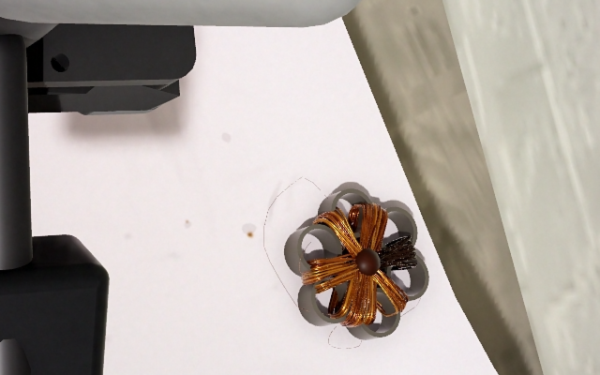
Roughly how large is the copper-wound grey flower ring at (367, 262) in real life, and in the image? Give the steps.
Actual size ~ 6.5 cm
Opposite edges: (337, 193), (377, 338)
Size in pixels = sqrt((377 - 337)**2 + (338 - 193)**2) = 150 px
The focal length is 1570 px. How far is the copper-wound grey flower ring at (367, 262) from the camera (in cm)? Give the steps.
Distance = focal length * actual size / size in pixels = 1570 * 6.5 / 150 = 68.0 cm
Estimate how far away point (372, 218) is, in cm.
67.9
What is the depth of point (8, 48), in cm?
29.6
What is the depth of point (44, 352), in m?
0.304
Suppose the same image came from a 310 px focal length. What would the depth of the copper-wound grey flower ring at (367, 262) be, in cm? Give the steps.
Distance = focal length * actual size / size in pixels = 310 * 6.5 / 150 = 13.4 cm
